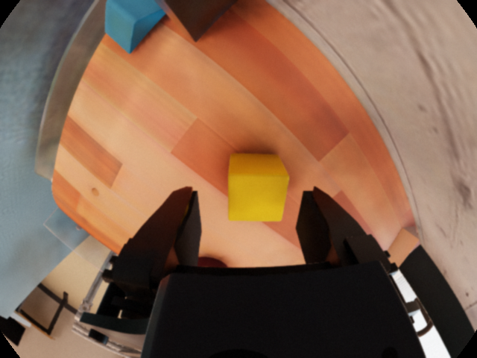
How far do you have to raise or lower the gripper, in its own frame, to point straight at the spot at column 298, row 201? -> 2.3 cm down
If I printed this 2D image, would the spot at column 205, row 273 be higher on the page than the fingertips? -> No
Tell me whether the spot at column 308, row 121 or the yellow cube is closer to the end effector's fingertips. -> The yellow cube
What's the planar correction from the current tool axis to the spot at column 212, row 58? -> 1.9 cm left / 6.9 cm up
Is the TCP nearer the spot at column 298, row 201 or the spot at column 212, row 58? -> The spot at column 298, row 201
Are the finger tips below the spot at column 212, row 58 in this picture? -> Yes
